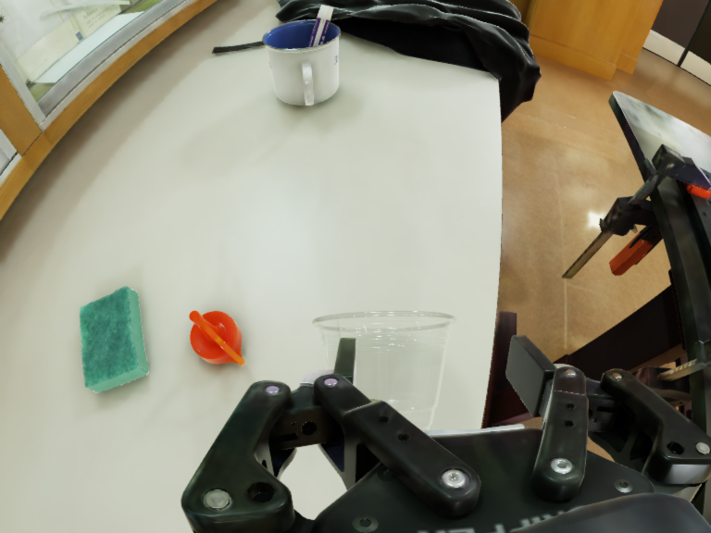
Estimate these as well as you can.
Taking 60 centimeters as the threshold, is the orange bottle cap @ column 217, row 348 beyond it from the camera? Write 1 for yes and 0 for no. 0
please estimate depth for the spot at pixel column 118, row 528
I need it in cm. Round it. About 19 centimeters.
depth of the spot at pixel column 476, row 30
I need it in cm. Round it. About 45 centimeters.
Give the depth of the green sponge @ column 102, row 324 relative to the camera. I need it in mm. That's 264 millimeters.
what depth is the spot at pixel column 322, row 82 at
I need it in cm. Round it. The depth is 41 centimeters.
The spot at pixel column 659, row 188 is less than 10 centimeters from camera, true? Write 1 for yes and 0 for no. 0
